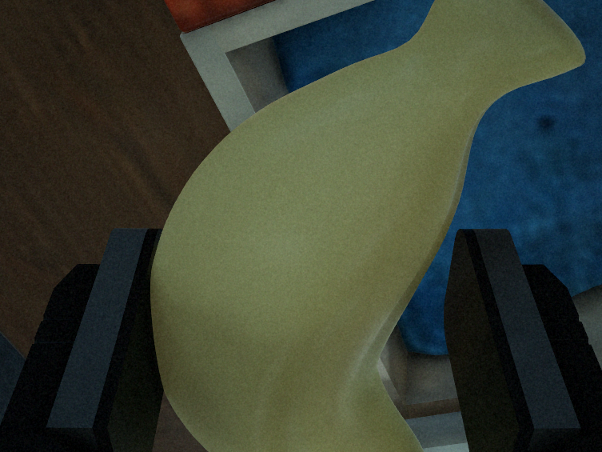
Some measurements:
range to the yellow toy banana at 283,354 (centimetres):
9.0
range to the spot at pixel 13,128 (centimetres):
25.0
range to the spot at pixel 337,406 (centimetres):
10.4
